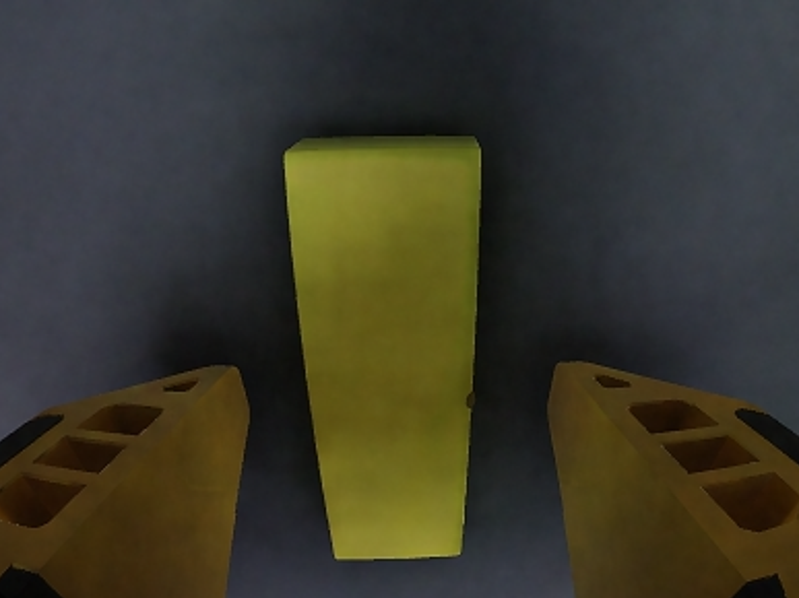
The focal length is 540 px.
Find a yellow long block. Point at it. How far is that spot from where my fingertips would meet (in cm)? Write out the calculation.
Where the fingertips would meet: at (393, 388), depth ≈ 9.9 cm
Yellow long block: at (378, 285), depth ≈ 8.6 cm
Ahead = object depth − fingertip depth = 8.6 − 9.9 = -1.3 cm
Right of the fingertips ≈ -0.2 cm
Down from the fingertips ≈ -1.9 cm
Straight-line distance = √(ahead² + right² + down²) = √((-1.3)² + (-0.2)² + (-1.9)²) = 2.3 cm
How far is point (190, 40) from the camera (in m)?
0.080
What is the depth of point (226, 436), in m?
0.090
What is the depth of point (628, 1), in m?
0.078
